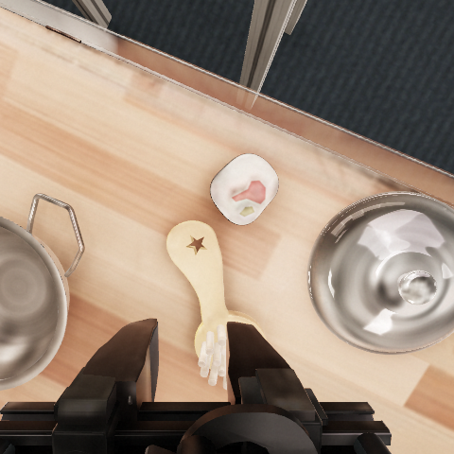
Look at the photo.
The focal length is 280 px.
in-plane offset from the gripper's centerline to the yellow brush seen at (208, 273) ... 0.3 inches to the right; 0.6 inches up.
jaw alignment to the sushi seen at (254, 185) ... 1.1 inches to the right; 2.5 inches up.
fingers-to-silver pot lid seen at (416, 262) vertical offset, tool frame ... 1.0 inches up.
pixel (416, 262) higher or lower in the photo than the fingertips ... Higher.
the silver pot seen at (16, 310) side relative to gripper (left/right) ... Left.
